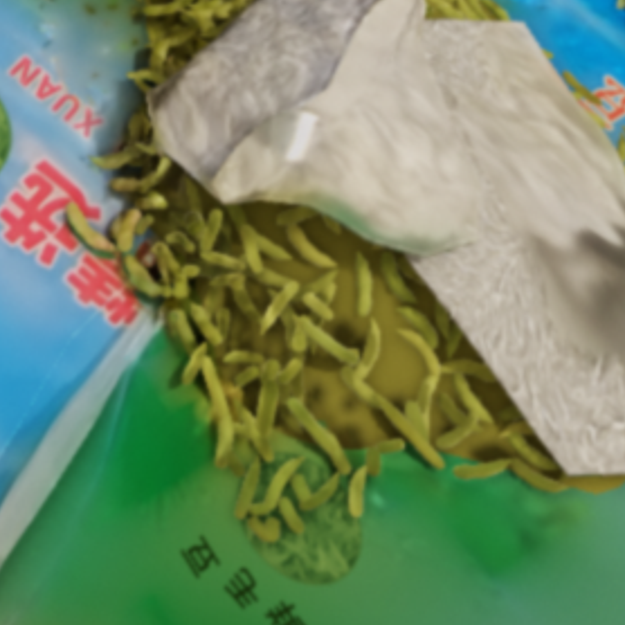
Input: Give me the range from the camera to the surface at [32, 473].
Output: About 97.4 cm.
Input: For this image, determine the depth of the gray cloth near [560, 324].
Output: About 107.5 cm.
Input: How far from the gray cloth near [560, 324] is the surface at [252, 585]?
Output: About 29.8 cm.
